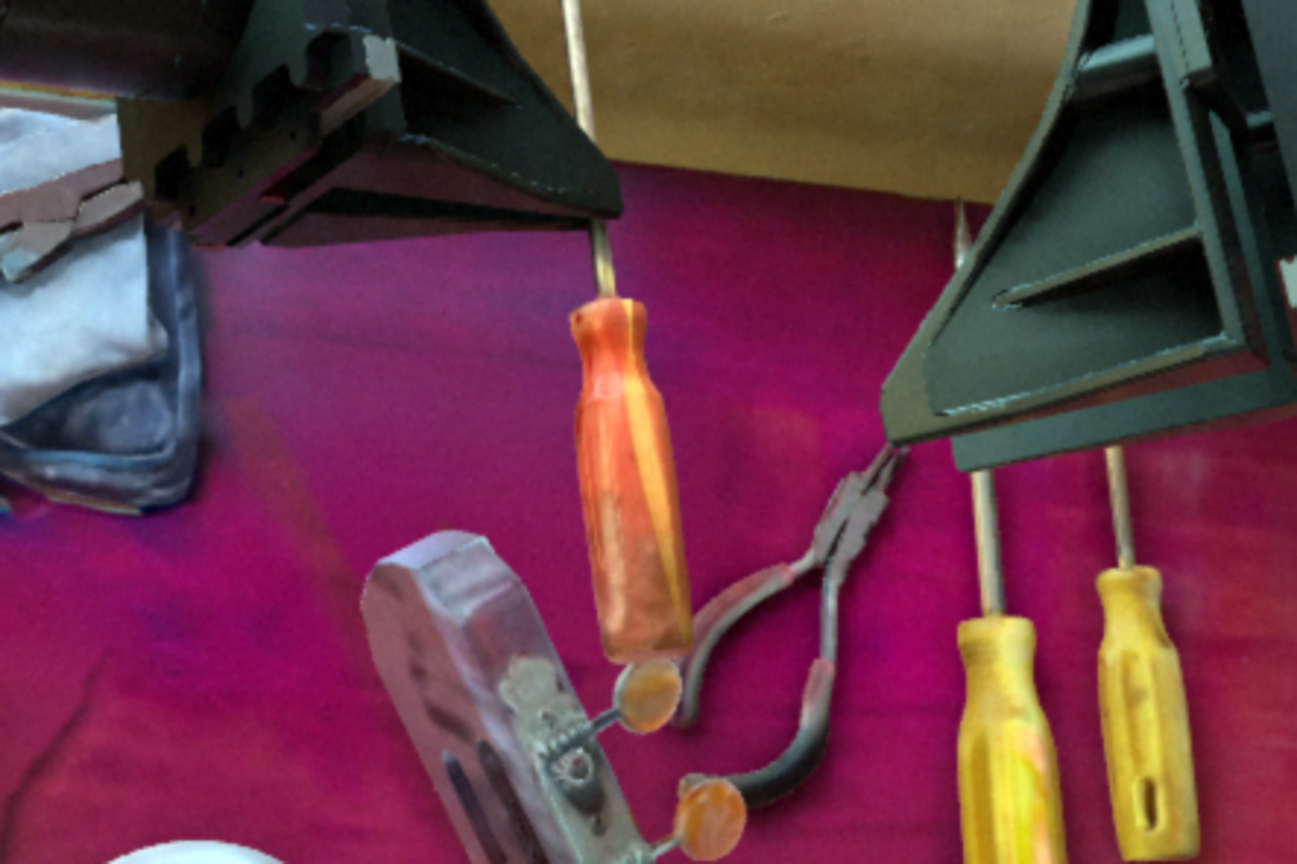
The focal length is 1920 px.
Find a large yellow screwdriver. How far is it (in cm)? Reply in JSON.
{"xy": [1008, 768], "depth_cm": 60.1}
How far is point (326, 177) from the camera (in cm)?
38.2
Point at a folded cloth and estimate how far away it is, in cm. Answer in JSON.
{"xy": [7, 338], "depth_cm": 61.8}
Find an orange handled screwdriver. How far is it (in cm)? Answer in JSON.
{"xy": [628, 560], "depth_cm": 40.3}
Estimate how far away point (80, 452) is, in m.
0.62
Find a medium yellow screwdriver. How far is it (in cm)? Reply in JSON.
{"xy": [1125, 689], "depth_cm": 62.4}
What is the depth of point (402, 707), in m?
0.54
